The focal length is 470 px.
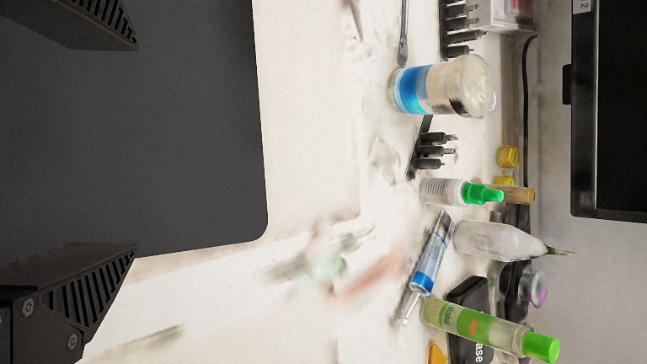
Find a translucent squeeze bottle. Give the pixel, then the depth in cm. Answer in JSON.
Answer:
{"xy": [520, 242], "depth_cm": 47.4}

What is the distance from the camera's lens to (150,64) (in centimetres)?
28.5

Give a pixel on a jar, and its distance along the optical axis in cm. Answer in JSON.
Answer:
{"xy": [412, 94], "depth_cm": 41.5}

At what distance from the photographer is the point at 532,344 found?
16.23 inches

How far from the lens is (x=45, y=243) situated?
0.828 ft

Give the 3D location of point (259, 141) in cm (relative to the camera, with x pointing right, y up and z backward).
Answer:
(-4.6, 2.9, -34.0)

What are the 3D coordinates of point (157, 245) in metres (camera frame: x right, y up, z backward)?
(-0.103, -0.039, -0.294)

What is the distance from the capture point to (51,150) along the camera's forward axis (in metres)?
0.252

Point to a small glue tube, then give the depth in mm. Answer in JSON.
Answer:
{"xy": [429, 259], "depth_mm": 473}

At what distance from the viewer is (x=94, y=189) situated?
0.878ft

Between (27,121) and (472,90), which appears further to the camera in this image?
(472,90)

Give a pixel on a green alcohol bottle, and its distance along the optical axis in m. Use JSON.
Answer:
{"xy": [510, 334], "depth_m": 0.425}

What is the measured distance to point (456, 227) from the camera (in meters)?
0.524

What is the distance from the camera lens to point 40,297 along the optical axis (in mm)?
128

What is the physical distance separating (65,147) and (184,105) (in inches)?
2.90

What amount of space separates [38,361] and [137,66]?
0.194 metres

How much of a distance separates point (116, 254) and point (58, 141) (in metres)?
0.115

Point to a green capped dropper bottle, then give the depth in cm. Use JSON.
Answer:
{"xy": [454, 189], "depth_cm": 44.8}

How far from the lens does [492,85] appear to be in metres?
0.410

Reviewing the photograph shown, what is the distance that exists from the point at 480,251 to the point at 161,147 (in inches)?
13.86

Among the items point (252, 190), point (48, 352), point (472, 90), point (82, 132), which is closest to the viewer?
point (48, 352)

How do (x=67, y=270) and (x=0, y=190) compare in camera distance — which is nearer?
(x=67, y=270)
